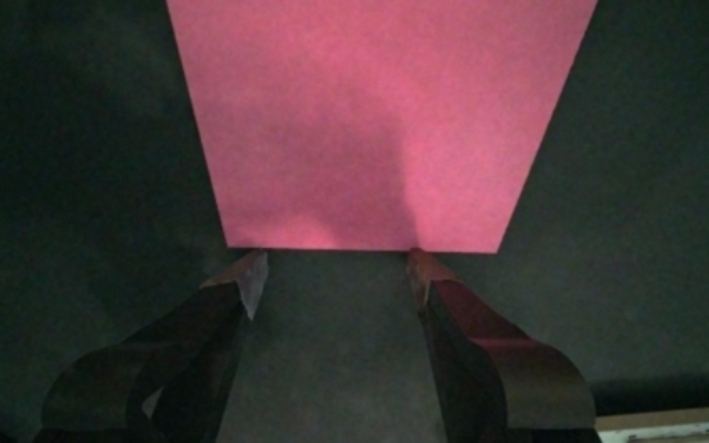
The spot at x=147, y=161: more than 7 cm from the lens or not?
yes
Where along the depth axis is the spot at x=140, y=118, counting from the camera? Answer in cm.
10.3
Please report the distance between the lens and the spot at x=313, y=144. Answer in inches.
4.2
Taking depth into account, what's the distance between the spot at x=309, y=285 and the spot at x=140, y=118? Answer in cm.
9.7
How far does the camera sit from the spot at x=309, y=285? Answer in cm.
14.9
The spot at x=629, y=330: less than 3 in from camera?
no
